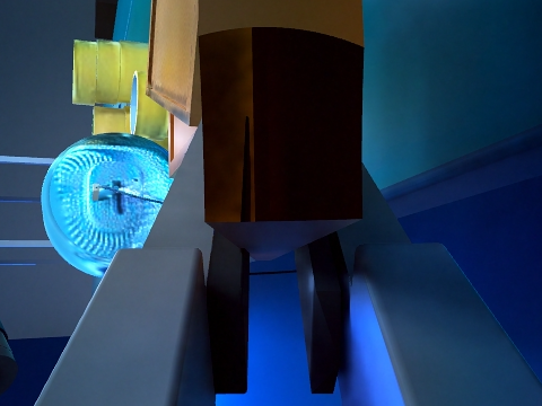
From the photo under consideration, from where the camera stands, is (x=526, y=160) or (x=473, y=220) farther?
(x=473, y=220)

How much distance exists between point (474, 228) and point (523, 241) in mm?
136

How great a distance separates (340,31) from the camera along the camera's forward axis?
1.7cm

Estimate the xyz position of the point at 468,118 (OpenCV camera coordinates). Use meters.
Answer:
(0.070, -0.030, 0.183)

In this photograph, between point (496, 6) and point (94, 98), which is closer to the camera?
point (496, 6)

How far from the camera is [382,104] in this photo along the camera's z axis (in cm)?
23.2

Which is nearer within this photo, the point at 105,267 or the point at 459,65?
the point at 459,65

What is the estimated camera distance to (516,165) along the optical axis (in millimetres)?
184

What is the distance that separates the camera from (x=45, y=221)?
0.505 m

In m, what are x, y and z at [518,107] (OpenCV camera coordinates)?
(0.078, -0.030, 0.163)

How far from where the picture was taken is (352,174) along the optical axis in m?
0.019

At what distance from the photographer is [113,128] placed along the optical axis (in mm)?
687

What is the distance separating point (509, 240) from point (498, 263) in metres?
0.060

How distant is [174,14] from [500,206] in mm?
945

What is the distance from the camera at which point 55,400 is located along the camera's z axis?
0.025 meters

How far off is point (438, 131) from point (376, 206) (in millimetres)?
157

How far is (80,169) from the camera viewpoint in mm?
527
